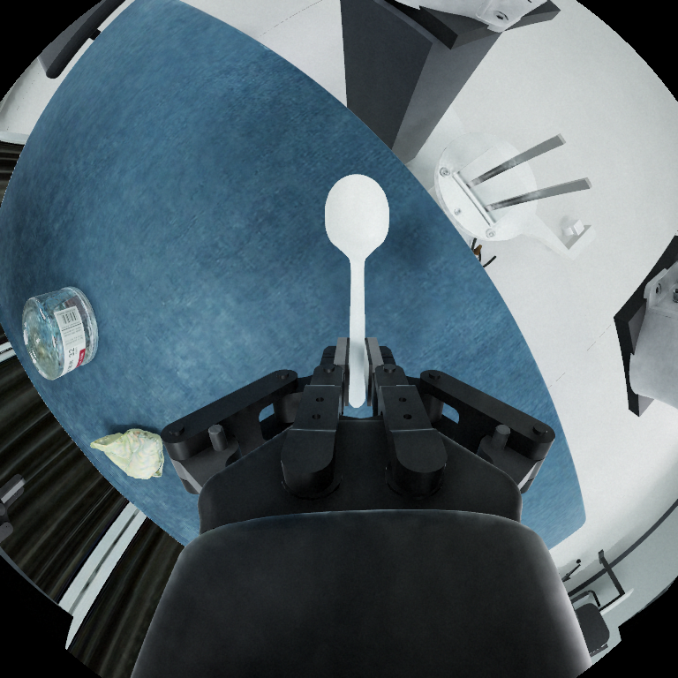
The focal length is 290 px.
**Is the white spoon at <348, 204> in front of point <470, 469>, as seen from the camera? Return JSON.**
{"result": false}

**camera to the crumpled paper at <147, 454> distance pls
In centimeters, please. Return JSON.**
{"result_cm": 26.4}

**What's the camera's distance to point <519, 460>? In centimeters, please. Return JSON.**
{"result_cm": 7.1}

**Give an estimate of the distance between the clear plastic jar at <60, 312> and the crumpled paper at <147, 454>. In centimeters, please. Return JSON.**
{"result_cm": 19.0}

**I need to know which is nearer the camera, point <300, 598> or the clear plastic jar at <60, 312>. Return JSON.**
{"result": "point <300, 598>"}

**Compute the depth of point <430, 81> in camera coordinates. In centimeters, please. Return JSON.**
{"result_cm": 24.1}

